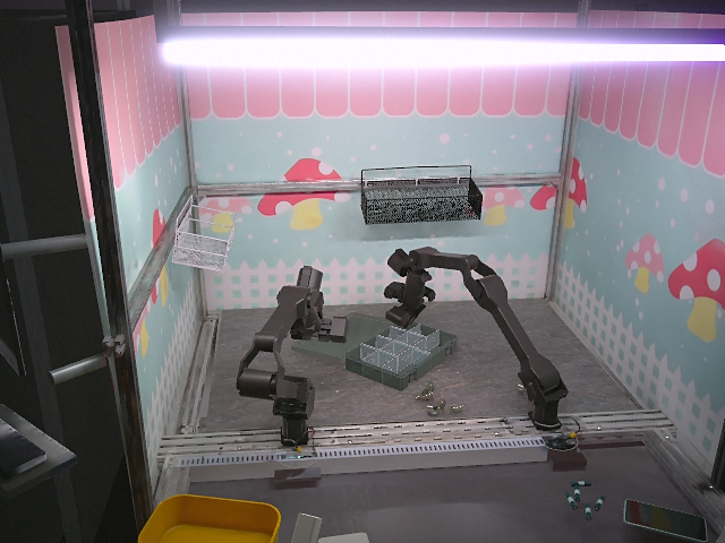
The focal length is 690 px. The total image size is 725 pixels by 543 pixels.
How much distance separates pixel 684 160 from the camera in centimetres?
159.9

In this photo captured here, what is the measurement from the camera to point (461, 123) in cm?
220.9

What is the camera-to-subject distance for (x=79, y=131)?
111.4 cm

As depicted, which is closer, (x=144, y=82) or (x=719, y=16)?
(x=719, y=16)

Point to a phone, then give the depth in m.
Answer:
(647, 515), 1.380 m

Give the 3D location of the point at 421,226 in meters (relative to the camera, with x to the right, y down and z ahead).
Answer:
(0.199, -0.150, 2.319)

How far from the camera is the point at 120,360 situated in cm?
121.6

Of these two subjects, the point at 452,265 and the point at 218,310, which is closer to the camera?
the point at 452,265

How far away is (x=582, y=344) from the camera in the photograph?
6.875 feet

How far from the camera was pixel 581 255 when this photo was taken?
2195 mm

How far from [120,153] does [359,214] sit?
102.2 cm

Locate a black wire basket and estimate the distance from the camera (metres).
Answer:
(474,203), 2.112 metres

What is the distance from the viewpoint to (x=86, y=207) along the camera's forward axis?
1132 mm

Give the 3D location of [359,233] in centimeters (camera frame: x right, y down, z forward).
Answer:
(-0.9, -12.6, 230.5)

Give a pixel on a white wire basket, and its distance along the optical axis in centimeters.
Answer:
(179, 240), 180.2 centimeters

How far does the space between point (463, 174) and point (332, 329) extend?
2.769 feet

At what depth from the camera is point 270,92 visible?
211.8 cm

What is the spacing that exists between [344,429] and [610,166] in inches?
41.55

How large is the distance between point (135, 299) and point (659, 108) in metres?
1.305

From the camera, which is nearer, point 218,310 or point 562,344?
point 562,344
